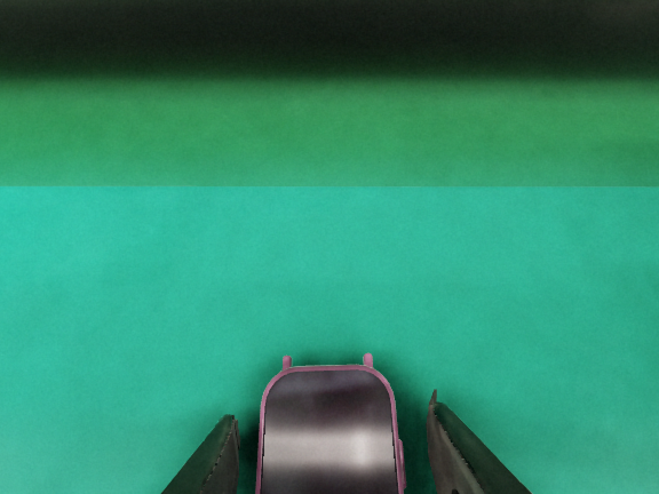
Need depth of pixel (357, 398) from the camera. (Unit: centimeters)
8.8 centimeters
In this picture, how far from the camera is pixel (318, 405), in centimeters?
8.8 centimeters
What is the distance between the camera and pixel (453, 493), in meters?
0.076 meters
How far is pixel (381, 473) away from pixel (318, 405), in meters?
0.022 meters
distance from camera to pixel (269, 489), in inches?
3.2 inches
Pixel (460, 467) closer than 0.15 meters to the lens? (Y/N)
Y
